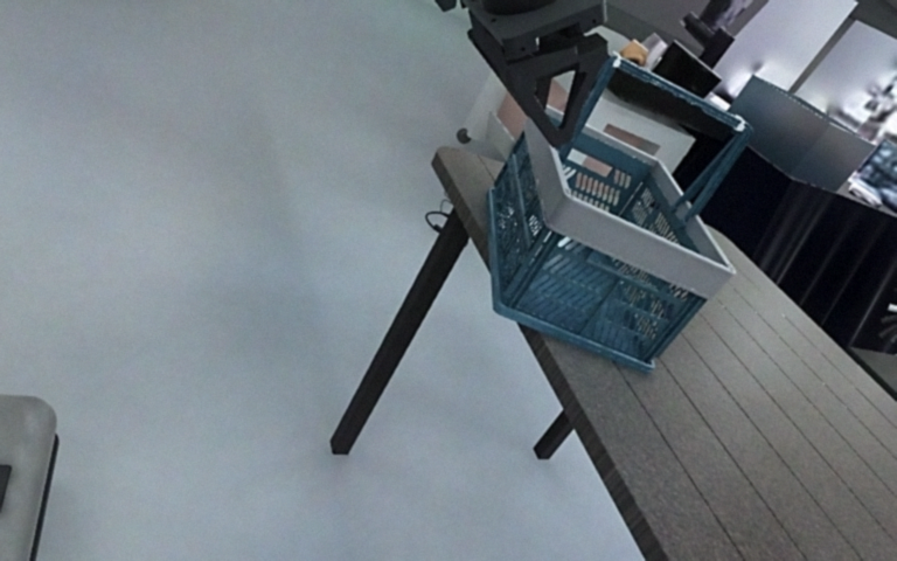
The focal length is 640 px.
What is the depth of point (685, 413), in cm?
68.0
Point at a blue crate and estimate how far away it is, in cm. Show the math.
Pixel: (547, 270)
Endpoints: (556, 337), (685, 90)
Span in the image = sqrt((685 - 556)^2 + (337 - 90)^2) = 279 px
Physical span ≈ 29.7 cm
Depth = focal length * physical span / span in the image = 640 * 29.7 / 279 = 68.1 cm
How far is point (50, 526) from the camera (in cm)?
95.2
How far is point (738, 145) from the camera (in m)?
0.706
